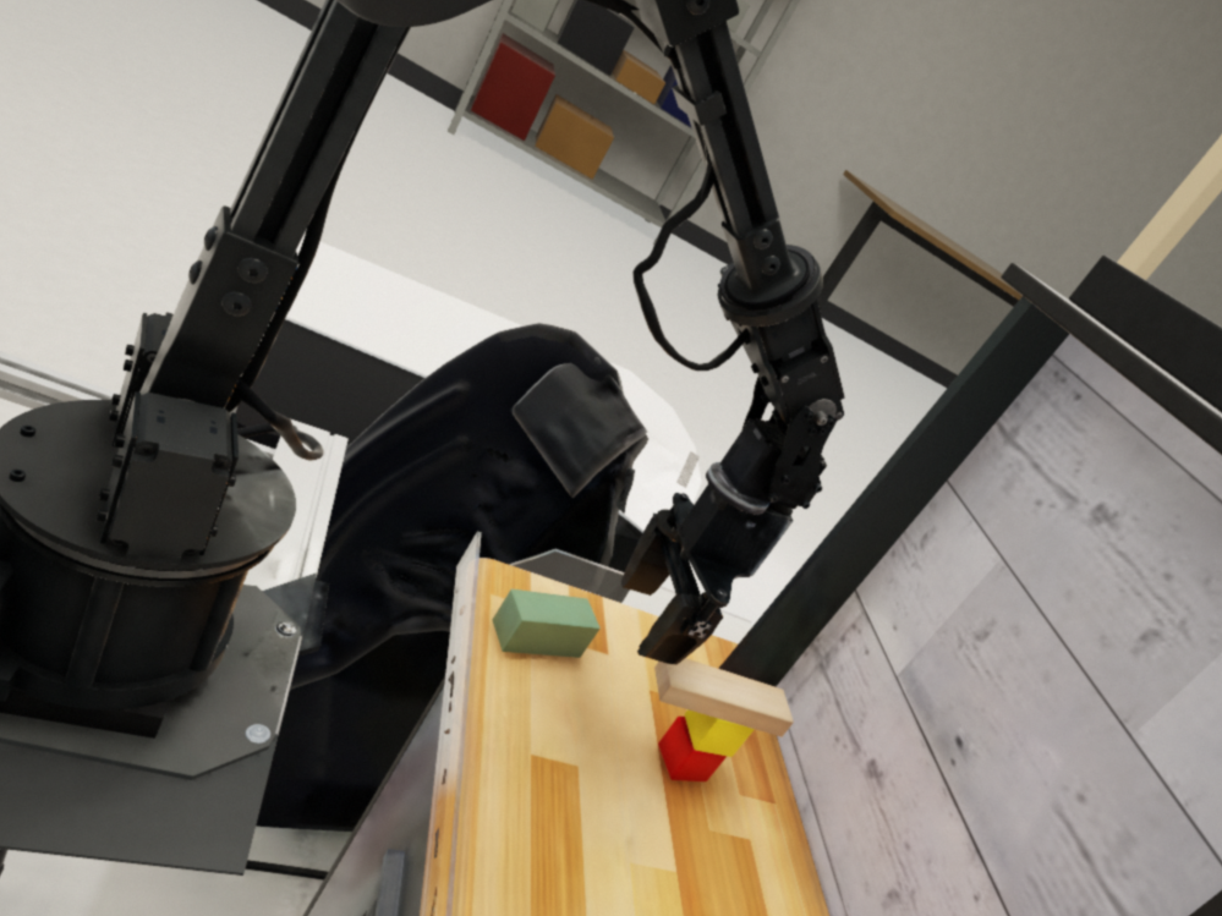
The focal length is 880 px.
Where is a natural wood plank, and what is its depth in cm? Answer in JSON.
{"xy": [750, 711], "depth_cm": 53.8}
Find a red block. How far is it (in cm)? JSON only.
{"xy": [703, 764], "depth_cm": 56.1}
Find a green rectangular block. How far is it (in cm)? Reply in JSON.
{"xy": [569, 624], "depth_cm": 57.9}
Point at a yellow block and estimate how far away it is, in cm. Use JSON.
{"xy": [725, 744], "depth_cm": 55.2}
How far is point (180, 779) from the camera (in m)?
0.359
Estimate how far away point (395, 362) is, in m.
0.884
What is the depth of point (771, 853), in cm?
55.8
